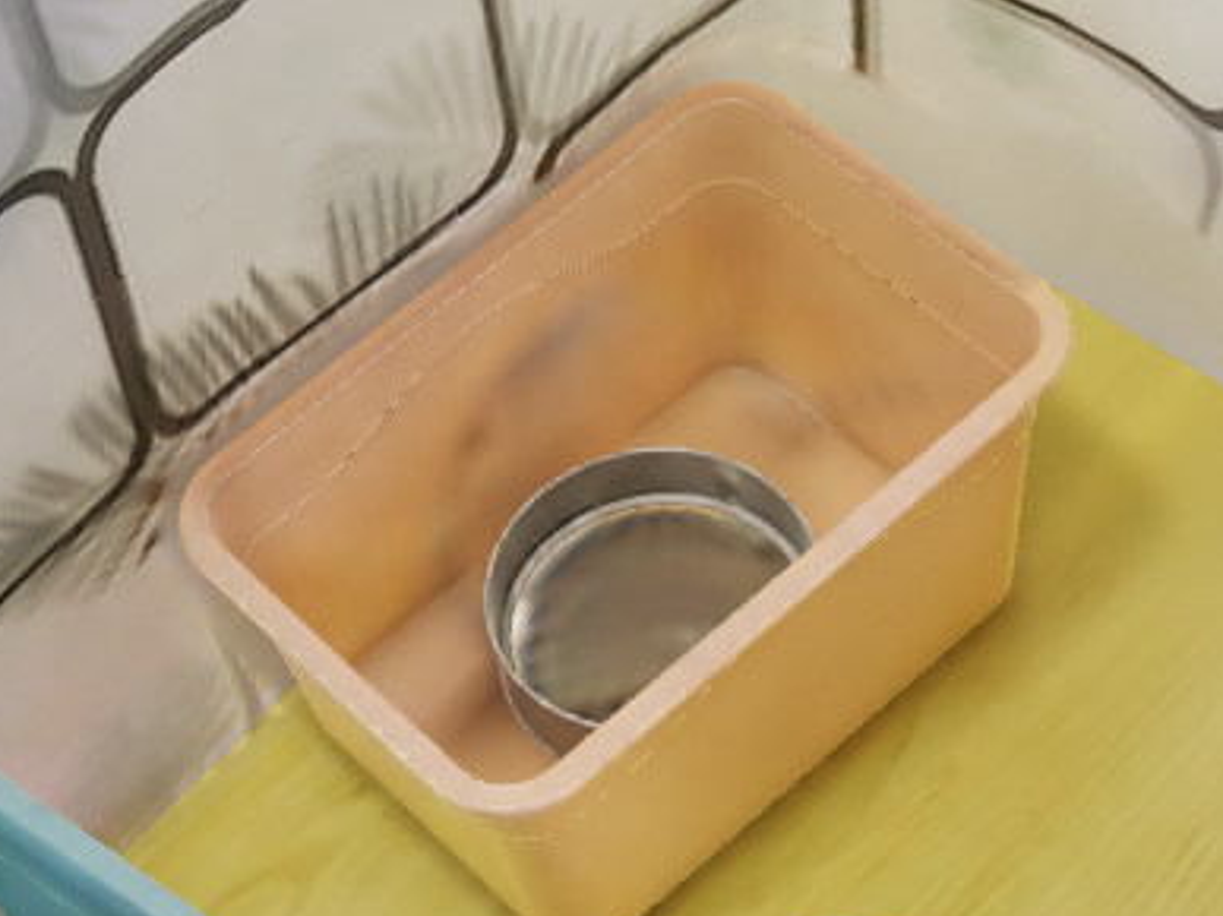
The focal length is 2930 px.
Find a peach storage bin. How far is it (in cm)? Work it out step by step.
Location: (908, 456)
Edge pixels: (351, 752), (960, 222)
Size in pixels = sqrt((960 - 351)^2 + (752 - 222)^2) = 807 px
Physical size: about 32.6 cm
Distance from the camera = focal length * physical size / size in pixels = 2930 * 32.6 / 807 = 118.4 cm
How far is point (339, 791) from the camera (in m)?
1.283
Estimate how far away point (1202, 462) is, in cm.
130.2
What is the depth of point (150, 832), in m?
1.286
